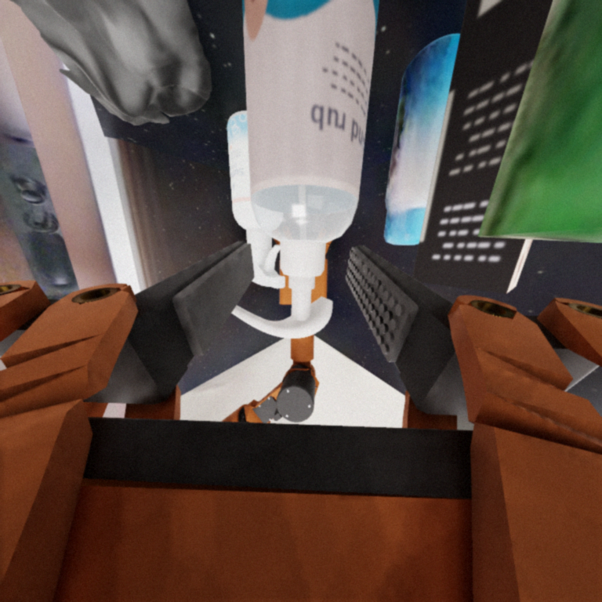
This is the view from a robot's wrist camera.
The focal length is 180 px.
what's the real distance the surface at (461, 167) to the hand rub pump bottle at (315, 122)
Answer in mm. 90
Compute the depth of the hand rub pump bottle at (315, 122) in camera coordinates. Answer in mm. 74
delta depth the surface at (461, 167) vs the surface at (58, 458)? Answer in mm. 87
